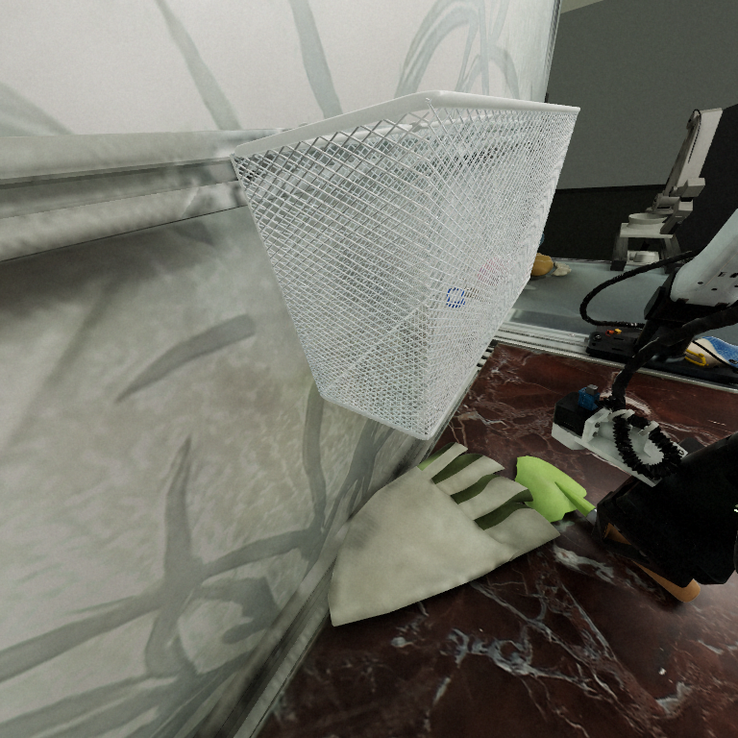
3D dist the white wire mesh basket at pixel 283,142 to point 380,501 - 0.35 meters
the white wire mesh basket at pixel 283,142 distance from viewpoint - 0.11 meters
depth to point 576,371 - 0.52 meters
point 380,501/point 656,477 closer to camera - point 656,477
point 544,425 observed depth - 0.43 meters
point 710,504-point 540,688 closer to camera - point 710,504
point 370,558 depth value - 0.30 meters
